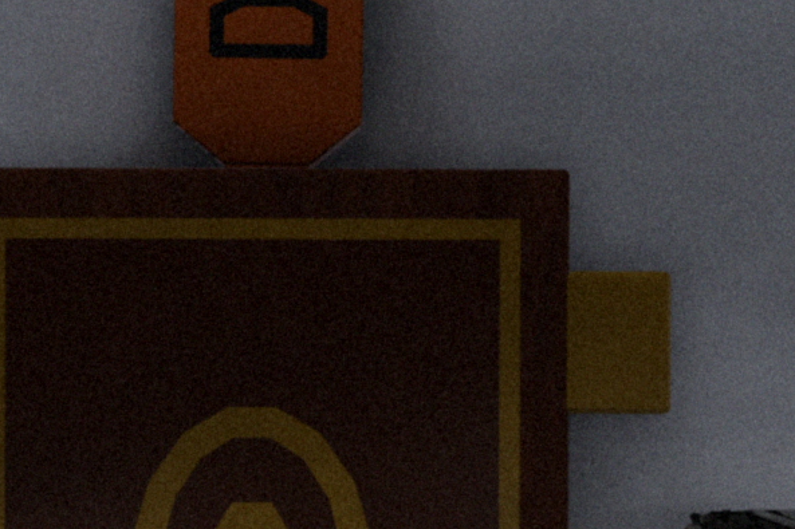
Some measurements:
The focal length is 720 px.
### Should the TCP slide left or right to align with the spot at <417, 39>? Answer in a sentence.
Relative to the gripper, the spot at <417, 39> is on the right.

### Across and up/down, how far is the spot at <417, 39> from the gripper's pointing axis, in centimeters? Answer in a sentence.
Aligning the claw with the spot at <417, 39> in the gripper's frame takes 2.1 centimeters right and 3.8 centimeters up.

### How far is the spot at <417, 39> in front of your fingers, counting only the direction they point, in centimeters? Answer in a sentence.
Only counting the approach direction, the spot at <417, 39> is forward of the fingertip plane by 3.9 centimeters.

